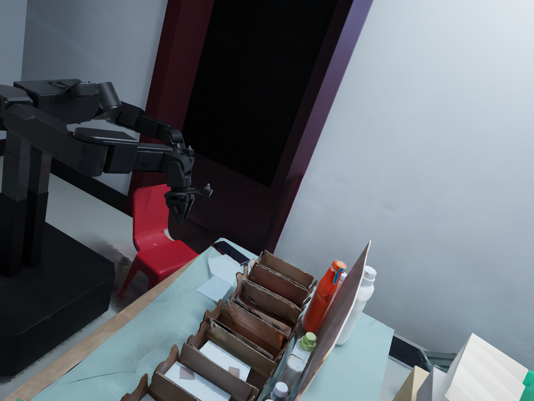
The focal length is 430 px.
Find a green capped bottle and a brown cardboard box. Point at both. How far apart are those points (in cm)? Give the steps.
Green capped bottle: pixel (292, 366), depth ≈ 118.5 cm
Brown cardboard box: pixel (295, 278), depth ≈ 157.7 cm
Difference across the image ≈ 17.7 cm
Depth difference = 157.7 − 118.5 = 39.2 cm
Straight-line distance = √(difference across the image² + depth difference²) = √(17.7² + 39.2²) = 43.0 cm
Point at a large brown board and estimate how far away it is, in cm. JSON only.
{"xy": [337, 317], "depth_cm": 118.6}
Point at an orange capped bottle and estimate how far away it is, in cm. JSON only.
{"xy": [328, 288], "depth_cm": 148.0}
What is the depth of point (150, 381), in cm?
118.0
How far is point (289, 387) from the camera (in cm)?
121.4
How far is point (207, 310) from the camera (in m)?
1.208
